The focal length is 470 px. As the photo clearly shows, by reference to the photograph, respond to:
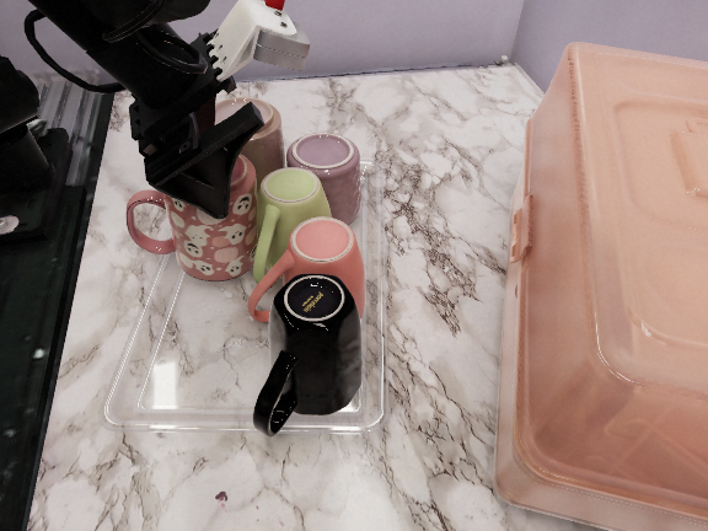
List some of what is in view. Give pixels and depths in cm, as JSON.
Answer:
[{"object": "black mug", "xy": [331, 315], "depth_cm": 35.2}]

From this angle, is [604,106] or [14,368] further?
[14,368]

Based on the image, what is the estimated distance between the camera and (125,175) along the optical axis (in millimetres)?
640

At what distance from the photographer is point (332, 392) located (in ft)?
1.293

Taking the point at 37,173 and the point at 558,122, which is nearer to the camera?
the point at 558,122

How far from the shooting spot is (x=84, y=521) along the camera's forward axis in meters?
0.369

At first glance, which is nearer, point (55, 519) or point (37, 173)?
point (55, 519)

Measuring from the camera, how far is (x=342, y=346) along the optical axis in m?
0.365

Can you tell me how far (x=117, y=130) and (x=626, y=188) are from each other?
676mm

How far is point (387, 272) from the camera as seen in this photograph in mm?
537

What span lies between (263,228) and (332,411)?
0.184 meters

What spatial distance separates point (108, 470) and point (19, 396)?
0.117 metres

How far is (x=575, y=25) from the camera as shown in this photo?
734 mm

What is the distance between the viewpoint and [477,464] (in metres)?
0.397

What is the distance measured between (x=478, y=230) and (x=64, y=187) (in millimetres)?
529

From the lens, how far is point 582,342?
244mm

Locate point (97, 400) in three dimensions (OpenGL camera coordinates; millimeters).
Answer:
(-227, -120, -434)

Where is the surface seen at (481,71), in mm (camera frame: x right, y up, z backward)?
(239, 362, -863)
